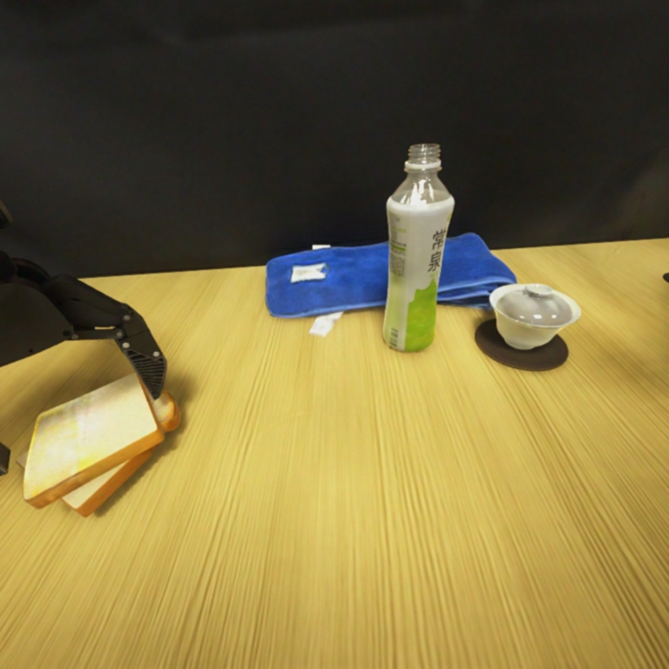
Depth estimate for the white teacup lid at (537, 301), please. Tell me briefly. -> Depth: 0.328 meters.
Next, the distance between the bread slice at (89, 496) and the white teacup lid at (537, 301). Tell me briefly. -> About 0.438 meters apart.
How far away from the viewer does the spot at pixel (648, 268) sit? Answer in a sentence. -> The depth is 0.497 meters.
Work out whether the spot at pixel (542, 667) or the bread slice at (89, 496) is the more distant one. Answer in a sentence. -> The bread slice at (89, 496) is further.
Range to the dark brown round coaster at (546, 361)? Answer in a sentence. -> It's 0.350 meters away.
